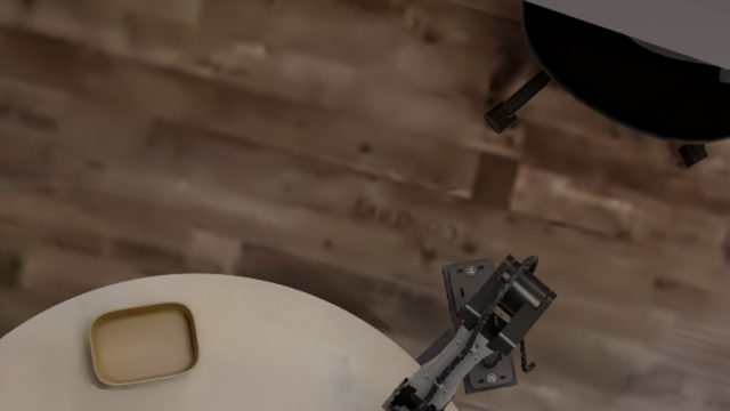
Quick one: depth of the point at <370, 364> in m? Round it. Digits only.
3.3

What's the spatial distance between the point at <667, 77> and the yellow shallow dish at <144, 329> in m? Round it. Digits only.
1.1

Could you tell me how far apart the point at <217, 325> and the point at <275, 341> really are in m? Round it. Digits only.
0.1

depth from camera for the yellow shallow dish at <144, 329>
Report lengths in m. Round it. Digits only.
3.3

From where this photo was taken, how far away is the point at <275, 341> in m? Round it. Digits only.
3.3

